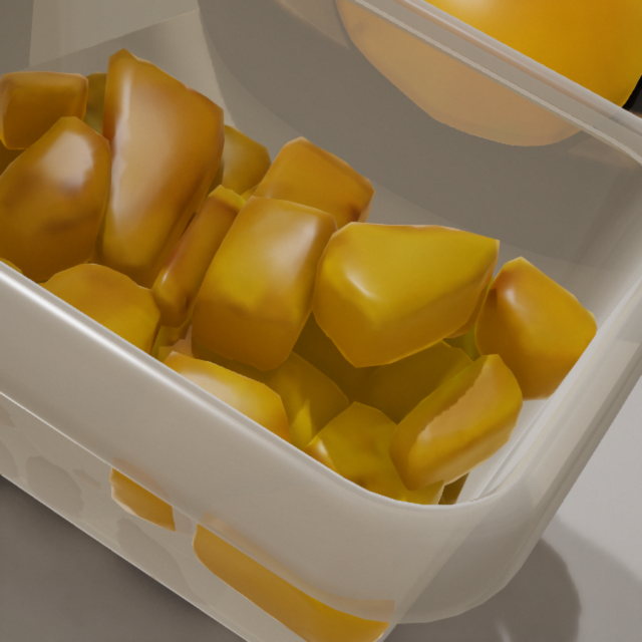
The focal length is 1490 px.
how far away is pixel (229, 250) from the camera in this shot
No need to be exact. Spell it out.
Thirty-one centimetres
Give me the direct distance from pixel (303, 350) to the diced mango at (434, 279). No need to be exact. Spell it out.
Four centimetres
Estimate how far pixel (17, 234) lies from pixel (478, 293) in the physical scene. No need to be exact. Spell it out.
Ten centimetres
